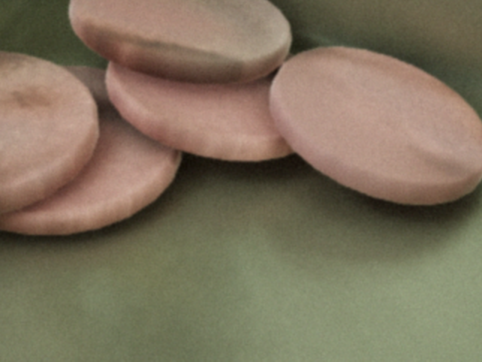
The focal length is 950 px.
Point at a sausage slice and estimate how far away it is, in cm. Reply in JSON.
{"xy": [229, 48], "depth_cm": 25.9}
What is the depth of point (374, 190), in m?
0.231
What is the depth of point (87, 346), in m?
0.198
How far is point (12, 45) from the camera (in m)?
0.280
